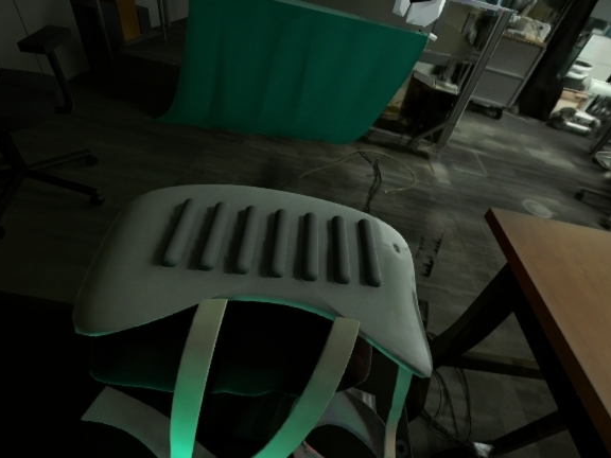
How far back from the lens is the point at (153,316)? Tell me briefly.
I'd say 13.0 centimeters.

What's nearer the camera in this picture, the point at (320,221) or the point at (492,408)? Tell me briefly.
The point at (320,221) is in front.

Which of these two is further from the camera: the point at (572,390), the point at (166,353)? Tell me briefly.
The point at (572,390) is further away.

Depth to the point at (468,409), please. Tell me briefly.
104.5 centimeters.

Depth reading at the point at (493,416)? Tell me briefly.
The depth is 104.2 centimeters.

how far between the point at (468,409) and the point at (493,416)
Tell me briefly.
Roughly 9.5 centimeters in a straight line.

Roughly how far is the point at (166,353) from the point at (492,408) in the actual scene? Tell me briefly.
About 131.9 centimeters, straight-line.

